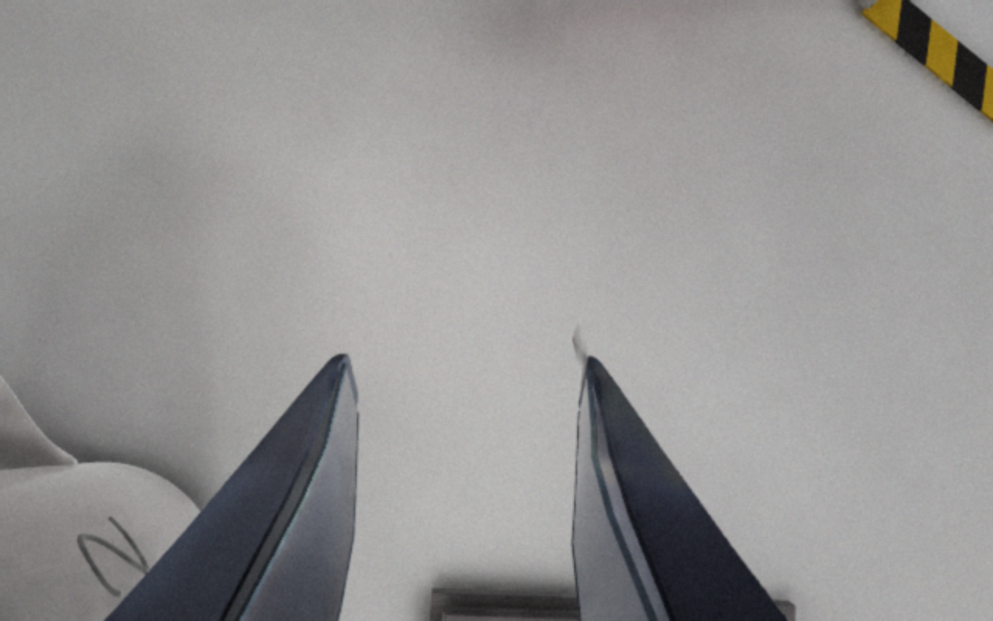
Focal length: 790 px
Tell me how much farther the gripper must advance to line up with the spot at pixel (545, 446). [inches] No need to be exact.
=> 3
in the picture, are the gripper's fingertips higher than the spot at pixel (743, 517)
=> yes
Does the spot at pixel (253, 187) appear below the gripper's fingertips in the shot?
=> no
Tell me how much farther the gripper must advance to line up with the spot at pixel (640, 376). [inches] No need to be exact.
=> 4
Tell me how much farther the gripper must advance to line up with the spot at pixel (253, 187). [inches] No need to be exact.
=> 6
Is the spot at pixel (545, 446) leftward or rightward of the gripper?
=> right
